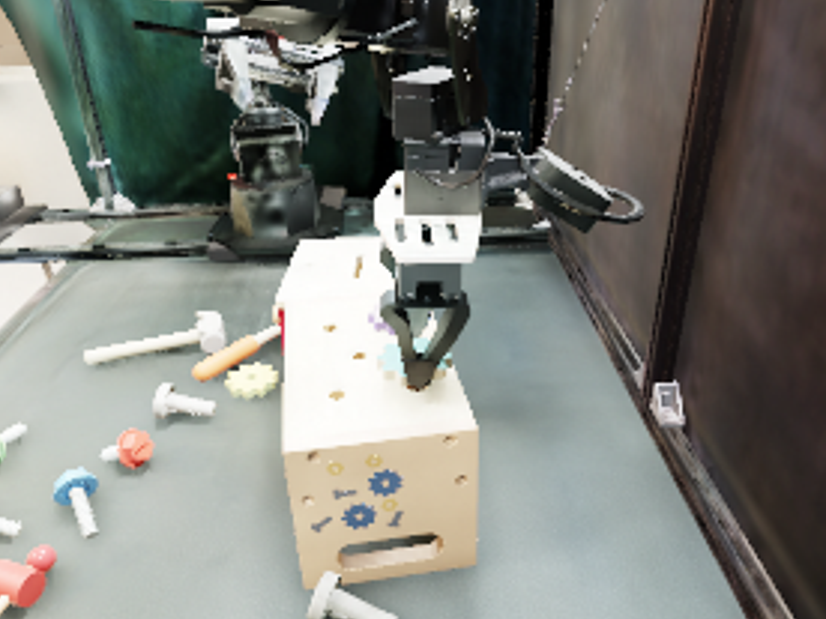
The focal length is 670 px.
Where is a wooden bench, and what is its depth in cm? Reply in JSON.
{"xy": [375, 447], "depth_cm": 43.0}
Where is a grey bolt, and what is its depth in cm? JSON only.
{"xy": [327, 590], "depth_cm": 44.0}
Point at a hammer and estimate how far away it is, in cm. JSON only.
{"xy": [210, 330], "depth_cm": 77.0}
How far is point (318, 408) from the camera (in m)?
0.461
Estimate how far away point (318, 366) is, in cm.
50.8
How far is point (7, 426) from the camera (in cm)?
66.7
